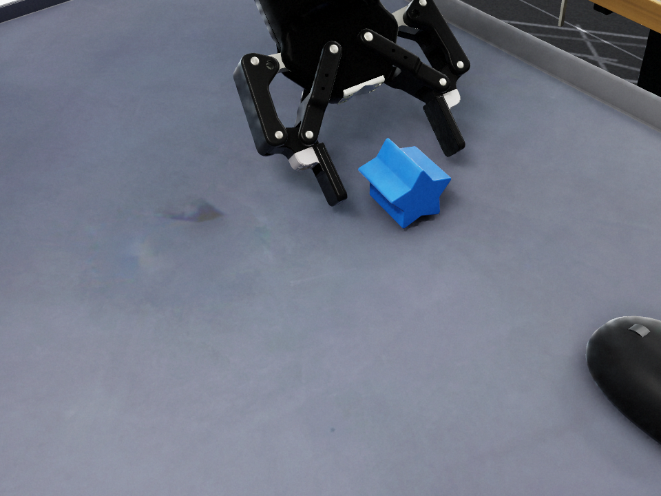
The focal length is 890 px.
the blue block seen at (396, 174) depth from viewpoint: 54.3 centimetres.
the surface at (220, 200) camera depth: 58.2 centimetres.
Distance (the surface at (350, 226), the surface at (222, 195)): 9.0 centimetres.
range to the surface at (222, 195): 58.5 centimetres.
estimated depth of the surface at (554, 223): 55.4 centimetres.
